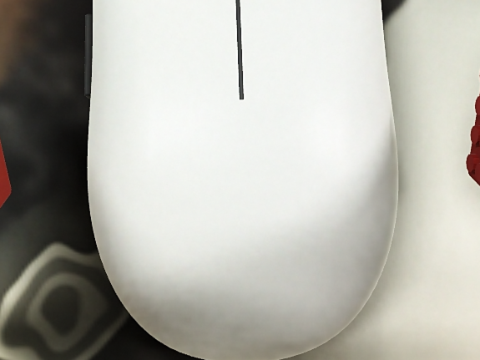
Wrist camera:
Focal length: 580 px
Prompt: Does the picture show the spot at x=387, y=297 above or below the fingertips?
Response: below

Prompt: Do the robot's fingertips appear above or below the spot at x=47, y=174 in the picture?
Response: above

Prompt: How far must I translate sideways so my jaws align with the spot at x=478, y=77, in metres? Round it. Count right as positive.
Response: 0.05

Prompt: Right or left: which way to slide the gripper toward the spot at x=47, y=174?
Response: left

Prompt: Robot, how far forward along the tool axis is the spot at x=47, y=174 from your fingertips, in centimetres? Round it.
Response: 1

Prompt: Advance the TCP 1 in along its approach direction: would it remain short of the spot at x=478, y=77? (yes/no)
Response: no

